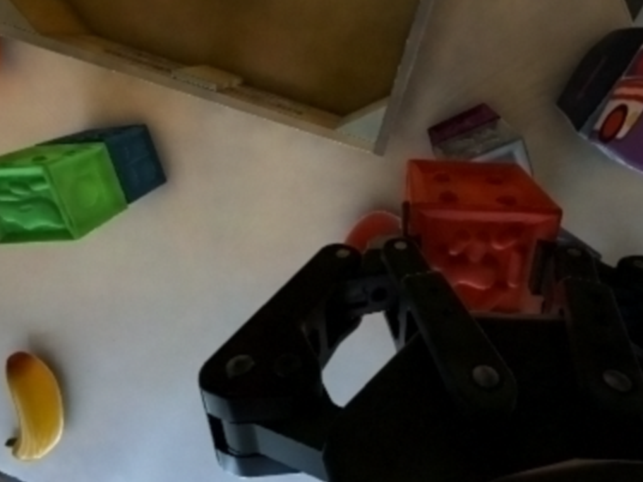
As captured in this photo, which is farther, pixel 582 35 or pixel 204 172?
pixel 204 172

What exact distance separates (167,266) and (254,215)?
114 mm

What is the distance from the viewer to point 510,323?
89mm

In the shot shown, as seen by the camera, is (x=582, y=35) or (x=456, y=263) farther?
(x=582, y=35)

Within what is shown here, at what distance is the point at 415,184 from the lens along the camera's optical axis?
0.141m

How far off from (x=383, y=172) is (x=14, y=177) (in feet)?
0.824

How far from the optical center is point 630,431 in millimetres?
62

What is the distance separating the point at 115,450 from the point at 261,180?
0.449 meters

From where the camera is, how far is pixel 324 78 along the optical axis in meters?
0.303

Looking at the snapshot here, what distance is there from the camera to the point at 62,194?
0.285 metres

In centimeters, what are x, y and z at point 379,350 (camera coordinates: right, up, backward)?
(7.2, -12.3, -43.9)

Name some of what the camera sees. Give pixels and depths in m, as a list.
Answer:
- blue block (129, 158): 0.343 m
- purple block (475, 115): 0.283 m
- green block (28, 184): 0.280 m
- yellow banana (36, 381): 0.508 m

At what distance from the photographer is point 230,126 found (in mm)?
345

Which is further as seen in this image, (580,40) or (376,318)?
(376,318)

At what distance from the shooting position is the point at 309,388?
0.080m

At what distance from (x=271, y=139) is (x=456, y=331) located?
29.4 cm

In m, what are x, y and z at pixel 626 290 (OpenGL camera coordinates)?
(0.093, -0.016, -0.101)

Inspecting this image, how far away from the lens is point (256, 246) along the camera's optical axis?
0.401 metres
